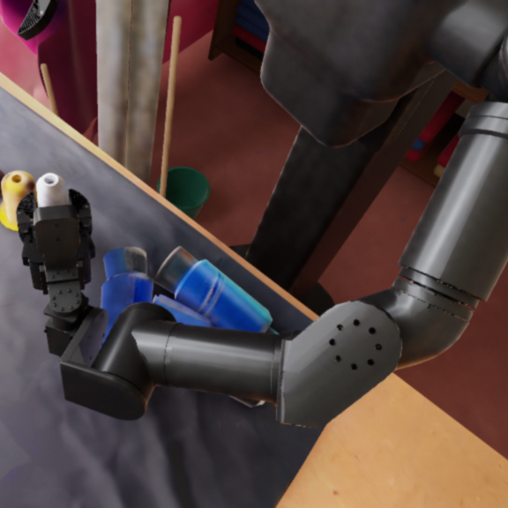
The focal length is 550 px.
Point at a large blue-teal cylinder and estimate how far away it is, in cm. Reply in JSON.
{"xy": [185, 271], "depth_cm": 83.4}
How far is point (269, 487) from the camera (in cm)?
75.1
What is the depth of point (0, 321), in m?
0.830
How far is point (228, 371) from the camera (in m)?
0.567
